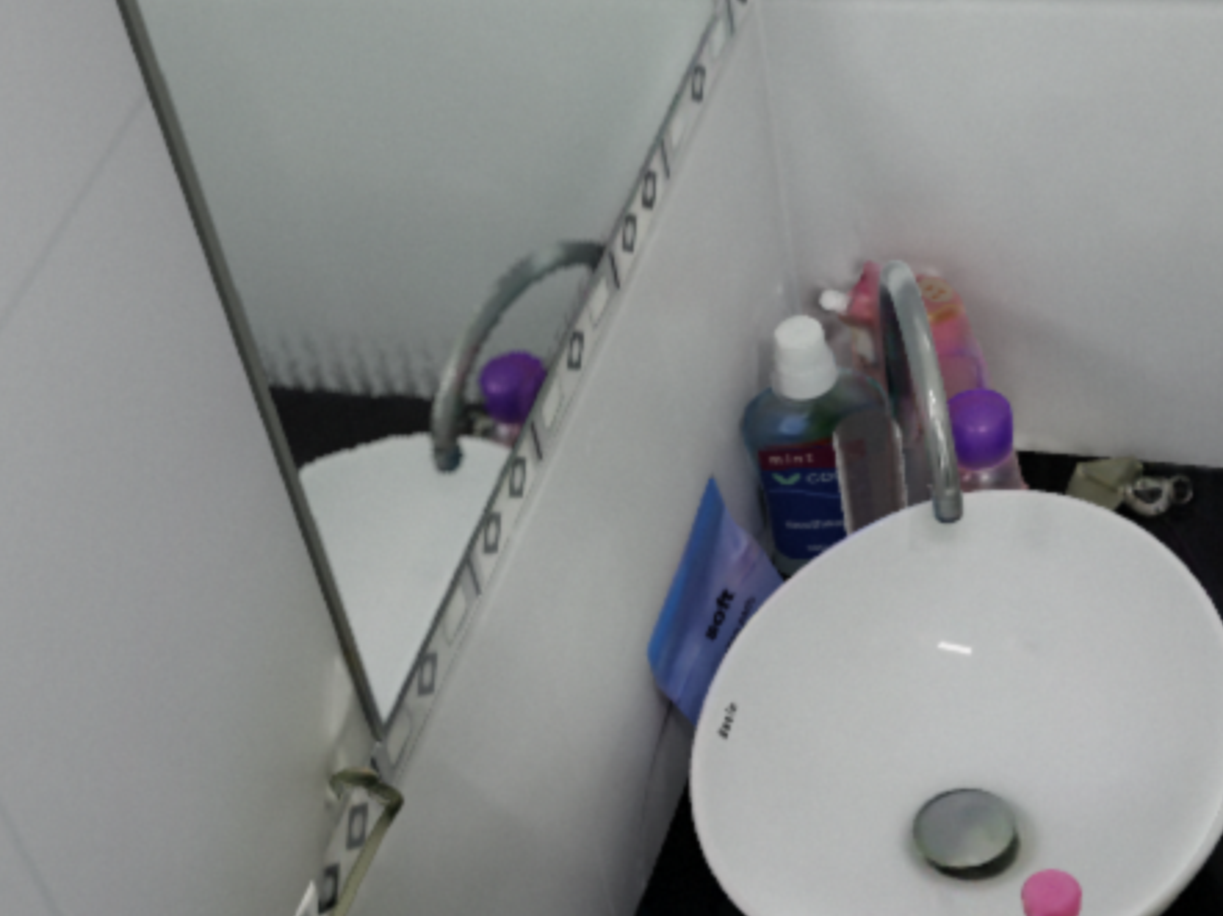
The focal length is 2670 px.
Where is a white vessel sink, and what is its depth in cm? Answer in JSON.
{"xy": [1088, 754], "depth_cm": 177.4}
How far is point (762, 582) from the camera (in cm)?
190.0
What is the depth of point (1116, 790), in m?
1.753
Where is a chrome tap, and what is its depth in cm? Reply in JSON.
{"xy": [900, 355], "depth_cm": 184.0}
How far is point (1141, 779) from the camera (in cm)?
174.5
